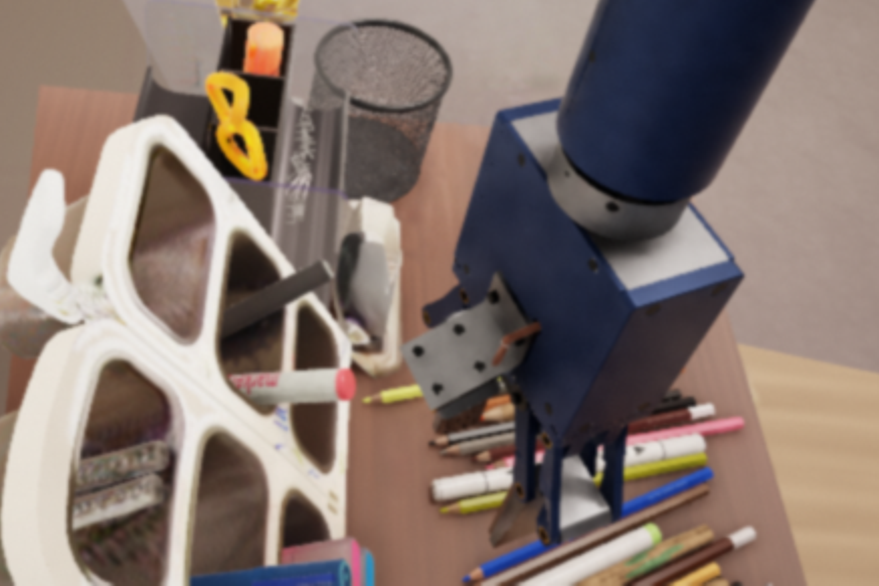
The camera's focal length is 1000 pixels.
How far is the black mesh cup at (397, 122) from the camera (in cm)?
68.2
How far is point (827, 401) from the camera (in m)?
0.965
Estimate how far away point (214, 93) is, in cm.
49.7
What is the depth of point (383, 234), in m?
0.628
